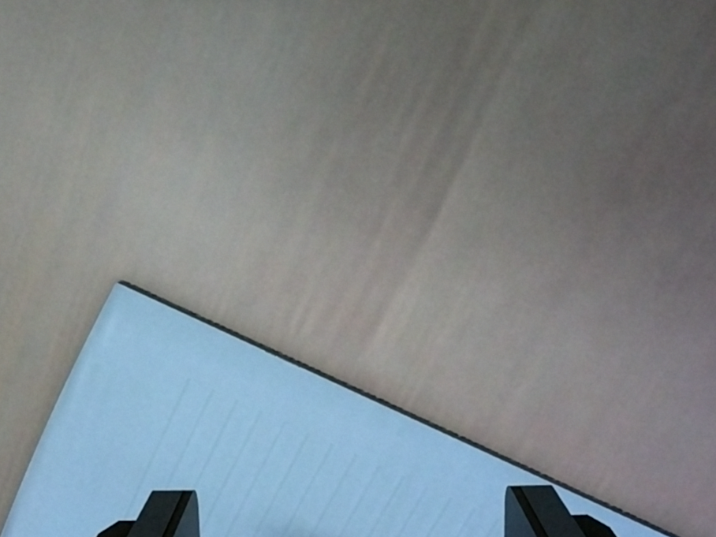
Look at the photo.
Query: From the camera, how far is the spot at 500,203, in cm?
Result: Close to 27.5 centimetres.
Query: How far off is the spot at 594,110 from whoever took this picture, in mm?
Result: About 266 millimetres.
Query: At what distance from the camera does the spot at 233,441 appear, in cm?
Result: Roughly 30.0 centimetres from the viewpoint.
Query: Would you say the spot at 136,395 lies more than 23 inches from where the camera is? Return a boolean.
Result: false
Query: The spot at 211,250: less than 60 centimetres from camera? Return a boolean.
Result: true
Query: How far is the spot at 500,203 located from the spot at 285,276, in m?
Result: Close to 0.065 metres.
